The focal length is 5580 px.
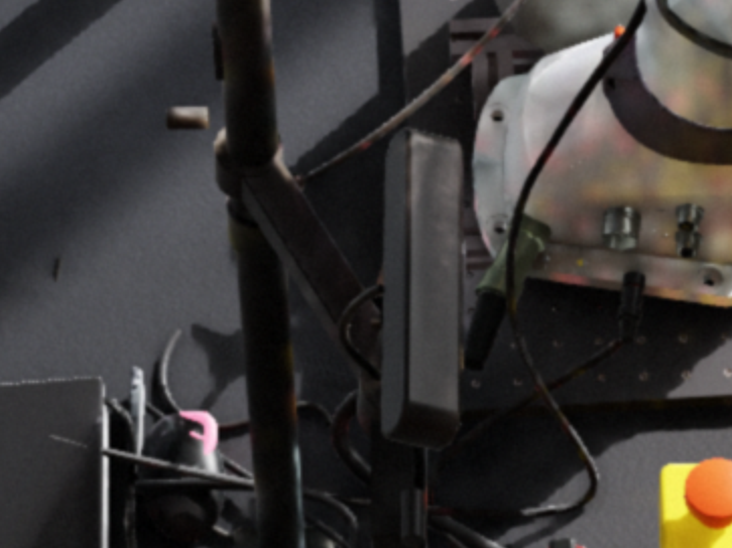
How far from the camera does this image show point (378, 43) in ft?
11.593

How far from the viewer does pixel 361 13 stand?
3.545 m

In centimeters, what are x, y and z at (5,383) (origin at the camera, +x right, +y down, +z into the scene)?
(-22.0, 6.7, 341.5)

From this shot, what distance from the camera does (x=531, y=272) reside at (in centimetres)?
339.0

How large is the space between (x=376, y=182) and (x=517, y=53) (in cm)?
11.9

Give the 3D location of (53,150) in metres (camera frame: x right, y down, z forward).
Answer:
(-0.195, -0.077, 3.499)

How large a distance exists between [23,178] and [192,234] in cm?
11.4

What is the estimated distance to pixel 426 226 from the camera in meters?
2.782

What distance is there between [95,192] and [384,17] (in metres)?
0.220

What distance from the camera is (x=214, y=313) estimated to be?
3.437m

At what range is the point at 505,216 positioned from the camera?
3.408 meters

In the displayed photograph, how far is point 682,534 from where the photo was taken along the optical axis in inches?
129.00

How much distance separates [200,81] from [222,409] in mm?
237

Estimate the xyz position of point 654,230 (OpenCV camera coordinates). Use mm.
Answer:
(174, -26, 3368)

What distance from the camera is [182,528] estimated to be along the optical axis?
3.341 metres

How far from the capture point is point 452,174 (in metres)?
2.805
